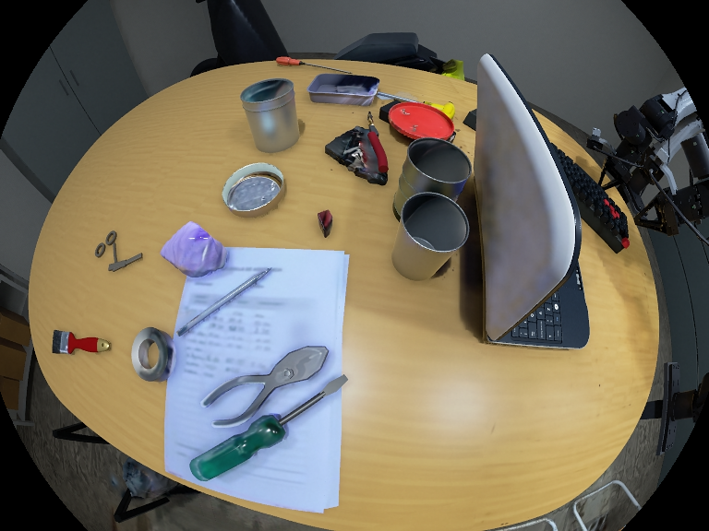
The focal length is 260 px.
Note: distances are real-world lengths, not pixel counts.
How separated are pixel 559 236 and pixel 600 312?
38.8cm

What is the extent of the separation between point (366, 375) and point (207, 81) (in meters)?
0.845

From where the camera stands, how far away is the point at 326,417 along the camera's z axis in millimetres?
237

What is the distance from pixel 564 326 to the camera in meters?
0.263

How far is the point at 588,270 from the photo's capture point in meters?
0.326

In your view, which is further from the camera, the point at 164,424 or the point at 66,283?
the point at 66,283

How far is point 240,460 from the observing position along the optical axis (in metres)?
0.190

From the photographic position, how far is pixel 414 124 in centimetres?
39.9

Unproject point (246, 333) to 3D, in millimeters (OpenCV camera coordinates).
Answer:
(-123, 77, 270)

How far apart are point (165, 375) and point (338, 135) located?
1.474 feet

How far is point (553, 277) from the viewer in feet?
0.350

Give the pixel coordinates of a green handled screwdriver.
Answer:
[242,445]

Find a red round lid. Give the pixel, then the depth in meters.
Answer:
[428, 115], 0.416 meters

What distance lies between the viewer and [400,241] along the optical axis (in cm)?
26.2

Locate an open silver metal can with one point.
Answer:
(269, 107)

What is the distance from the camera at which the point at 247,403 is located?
238 millimetres

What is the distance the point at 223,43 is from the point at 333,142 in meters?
1.305

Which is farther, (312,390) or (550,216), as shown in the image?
(312,390)

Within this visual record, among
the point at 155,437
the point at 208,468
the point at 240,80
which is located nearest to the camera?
the point at 208,468

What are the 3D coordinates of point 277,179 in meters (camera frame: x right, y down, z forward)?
(-0.116, -0.130, 0.364)
